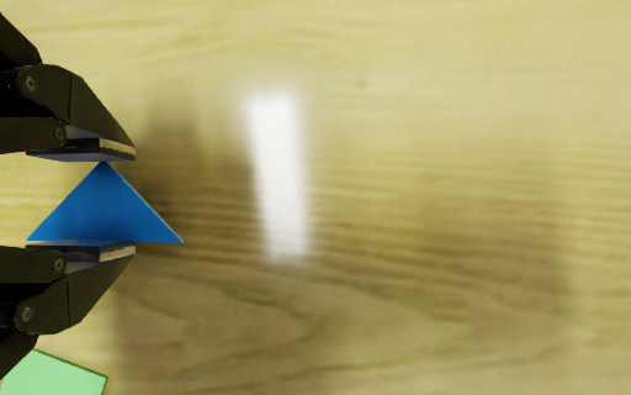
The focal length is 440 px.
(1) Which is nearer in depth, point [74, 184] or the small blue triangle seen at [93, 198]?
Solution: The small blue triangle seen at [93, 198].
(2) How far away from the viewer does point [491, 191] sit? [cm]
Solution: 17.4 cm.
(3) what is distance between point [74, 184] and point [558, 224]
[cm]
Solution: 19.8 cm.
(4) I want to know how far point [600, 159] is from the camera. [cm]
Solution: 17.0 cm.
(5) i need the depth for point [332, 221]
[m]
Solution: 0.179 m.
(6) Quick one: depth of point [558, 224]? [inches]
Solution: 6.7 in.
